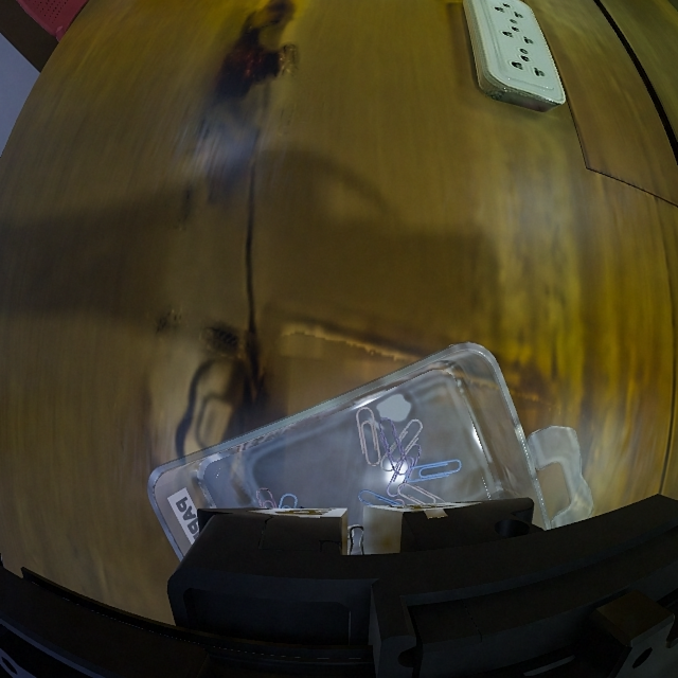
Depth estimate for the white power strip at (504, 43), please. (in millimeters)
156 millimetres
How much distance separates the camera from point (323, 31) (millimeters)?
181 millimetres
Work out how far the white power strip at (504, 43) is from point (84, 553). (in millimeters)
450 millimetres
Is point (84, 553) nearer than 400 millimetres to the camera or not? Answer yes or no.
yes
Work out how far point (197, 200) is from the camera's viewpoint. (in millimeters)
171 millimetres
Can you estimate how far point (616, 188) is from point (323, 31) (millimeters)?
235 millimetres
